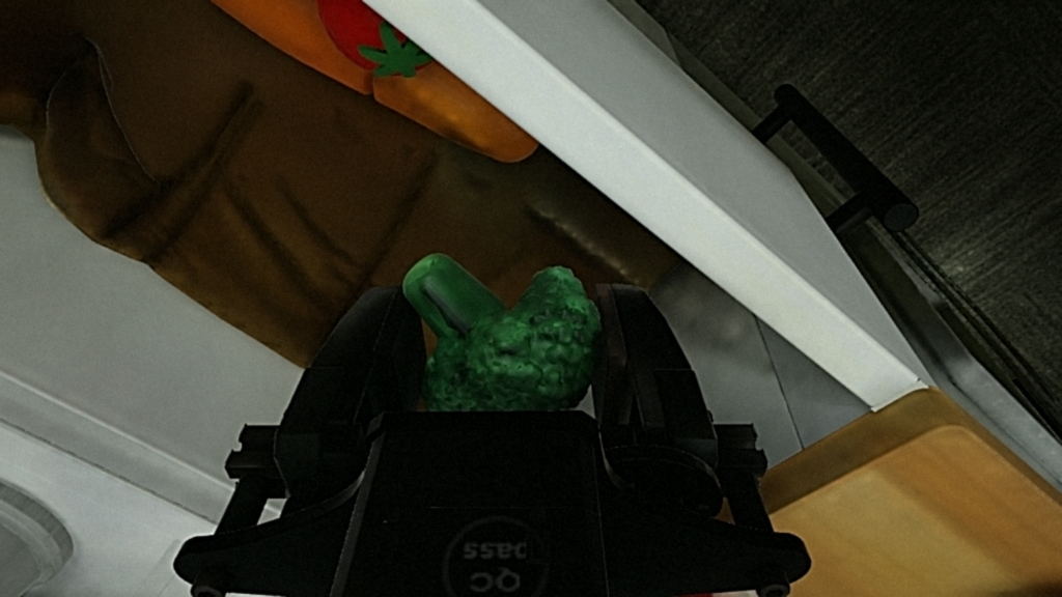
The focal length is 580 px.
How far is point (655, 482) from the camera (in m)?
0.10
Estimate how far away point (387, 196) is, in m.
0.21
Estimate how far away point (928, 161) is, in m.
0.63
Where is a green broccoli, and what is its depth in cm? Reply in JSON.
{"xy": [534, 360], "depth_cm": 11.9}
